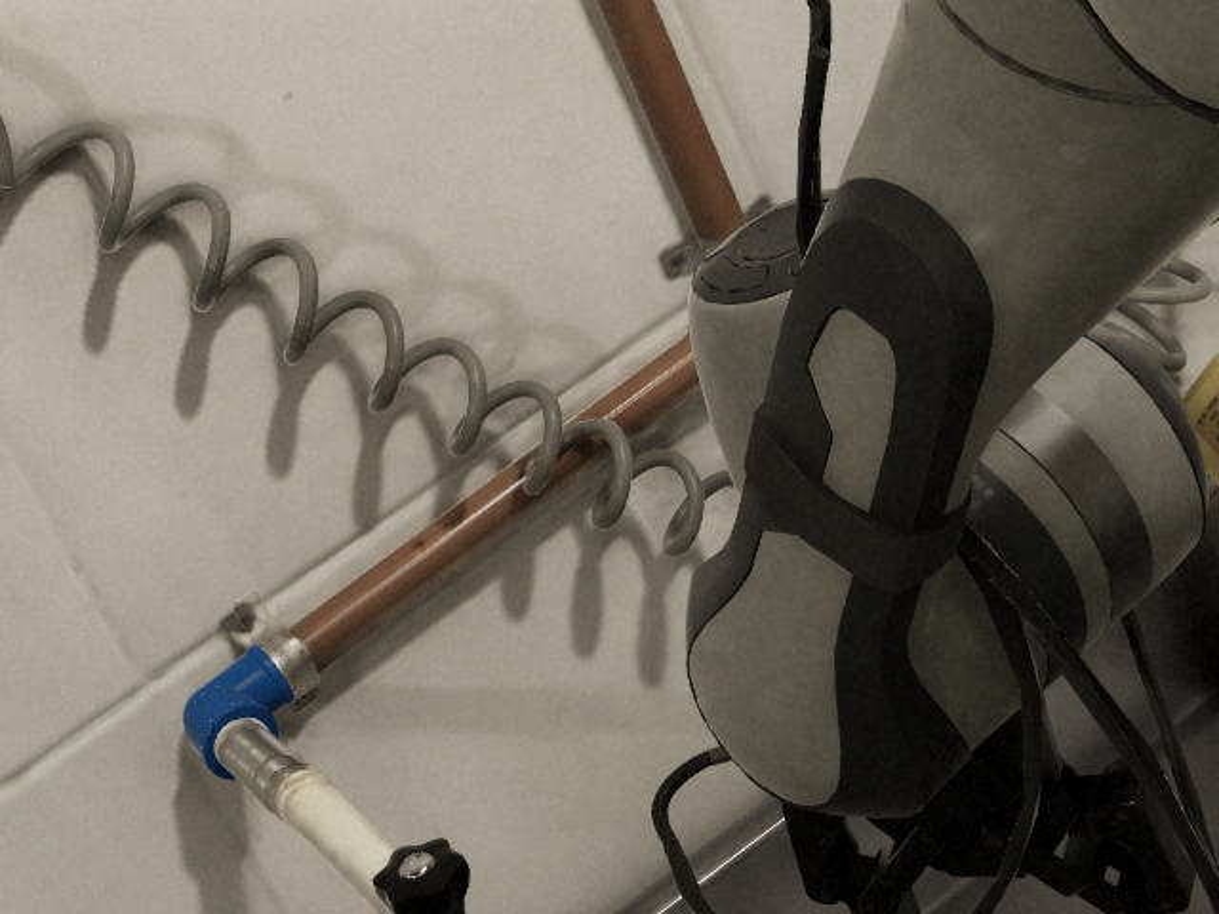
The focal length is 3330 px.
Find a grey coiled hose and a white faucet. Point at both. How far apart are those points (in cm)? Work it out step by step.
Grey coiled hose: at (111, 240), depth ≈ 129.3 cm
White faucet: at (313, 789), depth ≈ 130.9 cm
Gap across the image ≈ 22.8 cm
Depth gap = 130.9 - 129.3 = 1.6 cm
Straight-line distance = √(gap across the image² + depth gap²) = √(22.8² + 1.6²) = 22.9 cm
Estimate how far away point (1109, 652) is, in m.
1.60
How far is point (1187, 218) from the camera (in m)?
0.86
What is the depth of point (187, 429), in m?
1.37
